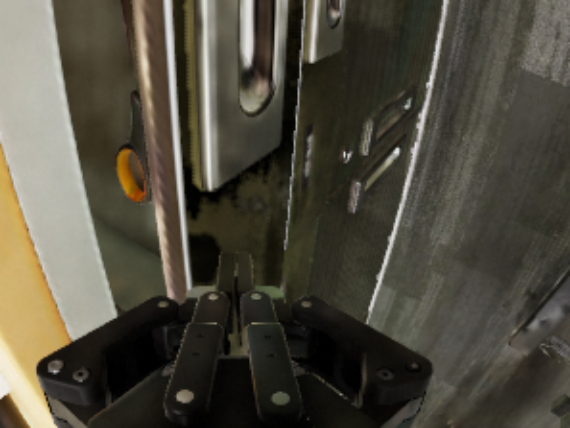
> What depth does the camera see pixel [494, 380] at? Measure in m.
approximately 1.235 metres
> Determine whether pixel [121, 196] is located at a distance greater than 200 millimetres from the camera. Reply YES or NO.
YES
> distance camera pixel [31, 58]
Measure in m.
approximately 0.144 metres
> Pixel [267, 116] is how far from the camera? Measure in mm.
approximately 184 millimetres
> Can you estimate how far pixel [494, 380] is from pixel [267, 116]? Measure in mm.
approximately 1374 millimetres
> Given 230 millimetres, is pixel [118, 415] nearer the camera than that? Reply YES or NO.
YES
